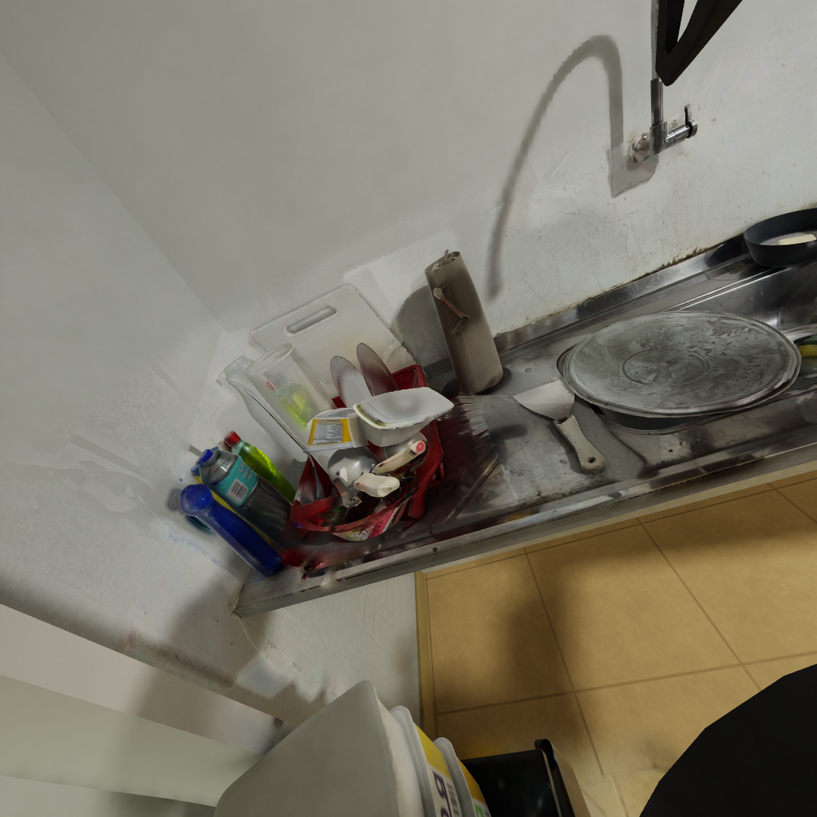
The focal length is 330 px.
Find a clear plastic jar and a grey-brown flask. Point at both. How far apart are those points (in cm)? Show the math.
Clear plastic jar: pixel (297, 379), depth ~ 57.5 cm
Grey-brown flask: pixel (471, 344), depth ~ 68.5 cm
Gap across the image ~ 33.8 cm
Depth gap = 68.5 - 57.5 = 11.0 cm
Distance = sqrt(gap across the image**2 + depth gap**2) = sqrt(33.8**2 + 11.0**2) = 35.5 cm
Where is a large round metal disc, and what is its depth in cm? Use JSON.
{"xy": [637, 361], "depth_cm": 63.8}
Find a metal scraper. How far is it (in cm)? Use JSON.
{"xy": [538, 400], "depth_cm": 64.1}
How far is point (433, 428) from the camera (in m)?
0.59
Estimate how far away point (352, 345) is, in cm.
81.9
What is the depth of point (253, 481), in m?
0.55
